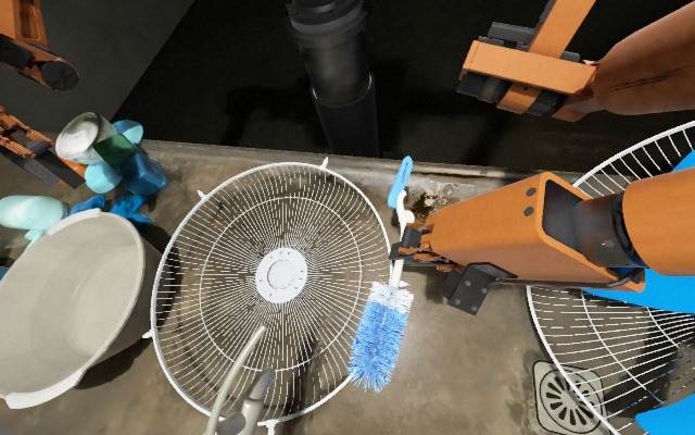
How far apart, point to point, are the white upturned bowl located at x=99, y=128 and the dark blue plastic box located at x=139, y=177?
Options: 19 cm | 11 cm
19 cm
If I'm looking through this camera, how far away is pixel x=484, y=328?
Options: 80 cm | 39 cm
39 cm
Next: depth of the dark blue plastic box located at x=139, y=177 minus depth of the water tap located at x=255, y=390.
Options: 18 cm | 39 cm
39 cm
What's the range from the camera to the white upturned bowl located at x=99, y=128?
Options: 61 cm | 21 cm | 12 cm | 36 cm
61 cm
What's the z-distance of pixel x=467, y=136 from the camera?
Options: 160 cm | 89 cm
160 cm
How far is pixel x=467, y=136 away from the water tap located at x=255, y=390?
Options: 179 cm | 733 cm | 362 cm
179 cm
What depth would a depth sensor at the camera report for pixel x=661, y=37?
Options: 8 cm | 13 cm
13 cm
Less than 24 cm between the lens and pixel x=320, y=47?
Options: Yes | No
No
